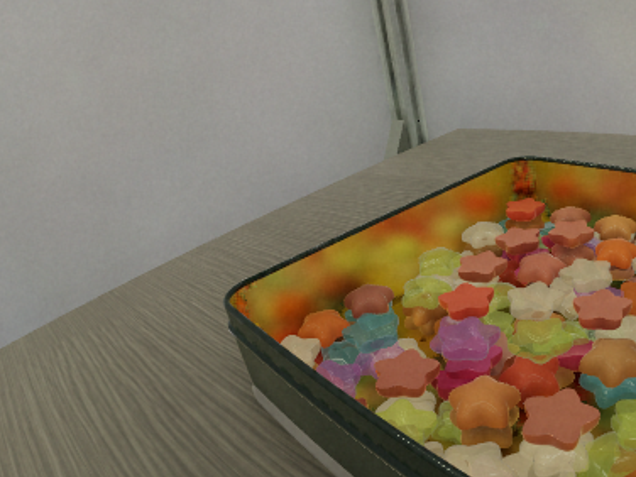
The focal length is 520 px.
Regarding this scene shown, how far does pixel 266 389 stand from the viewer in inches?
6.69

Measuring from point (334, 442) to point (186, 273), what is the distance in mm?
214

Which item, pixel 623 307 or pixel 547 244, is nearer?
pixel 623 307

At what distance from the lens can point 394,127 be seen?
0.56m

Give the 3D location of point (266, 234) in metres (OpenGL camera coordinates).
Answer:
(-0.036, 0.003, -0.356)

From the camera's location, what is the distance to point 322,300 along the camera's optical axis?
0.680 feet

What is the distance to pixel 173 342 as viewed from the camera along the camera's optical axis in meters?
0.24

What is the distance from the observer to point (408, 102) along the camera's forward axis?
21.51 inches

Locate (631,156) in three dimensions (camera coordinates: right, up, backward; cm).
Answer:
(23.3, 6.2, -33.2)

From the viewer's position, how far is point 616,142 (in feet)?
1.22

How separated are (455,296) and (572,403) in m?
0.07

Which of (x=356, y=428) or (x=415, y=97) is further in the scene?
(x=415, y=97)

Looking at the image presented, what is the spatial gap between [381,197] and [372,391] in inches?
8.59

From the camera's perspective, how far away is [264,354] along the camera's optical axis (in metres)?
0.15

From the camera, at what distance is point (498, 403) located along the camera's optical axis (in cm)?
12.6

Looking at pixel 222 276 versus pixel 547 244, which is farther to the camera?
pixel 222 276

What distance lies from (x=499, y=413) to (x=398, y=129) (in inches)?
18.31
